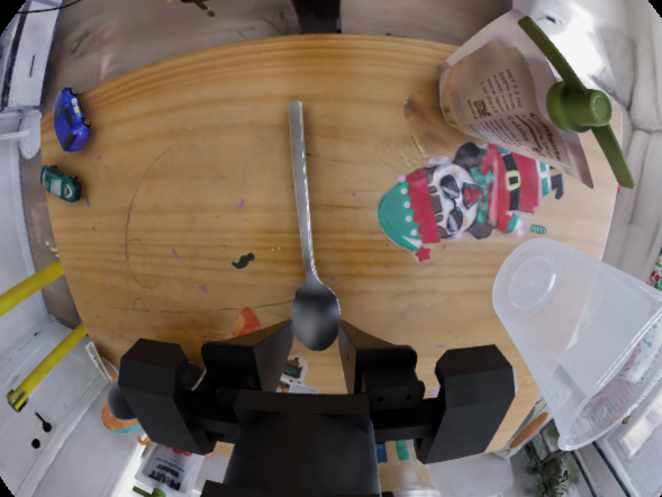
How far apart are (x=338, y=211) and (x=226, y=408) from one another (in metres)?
0.140

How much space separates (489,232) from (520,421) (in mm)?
320

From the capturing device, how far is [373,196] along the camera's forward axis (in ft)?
0.610

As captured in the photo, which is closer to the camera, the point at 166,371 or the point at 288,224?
the point at 166,371

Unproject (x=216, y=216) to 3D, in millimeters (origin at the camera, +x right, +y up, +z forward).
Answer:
(-86, 24, 195)

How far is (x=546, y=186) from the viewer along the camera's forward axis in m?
0.174

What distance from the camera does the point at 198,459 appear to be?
0.902 ft

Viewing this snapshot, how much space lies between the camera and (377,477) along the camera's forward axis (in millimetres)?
71

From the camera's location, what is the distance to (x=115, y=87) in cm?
15.7

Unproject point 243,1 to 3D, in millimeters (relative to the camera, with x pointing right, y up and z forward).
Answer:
(-383, 1066, 822)

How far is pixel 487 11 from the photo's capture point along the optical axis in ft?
2.539

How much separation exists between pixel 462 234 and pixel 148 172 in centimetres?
24.9

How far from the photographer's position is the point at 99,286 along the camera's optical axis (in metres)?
0.225

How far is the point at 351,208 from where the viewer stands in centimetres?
19.0

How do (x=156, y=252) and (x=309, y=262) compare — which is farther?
(x=156, y=252)

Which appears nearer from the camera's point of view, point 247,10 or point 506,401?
point 506,401

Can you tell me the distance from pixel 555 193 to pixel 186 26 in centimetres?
145.3
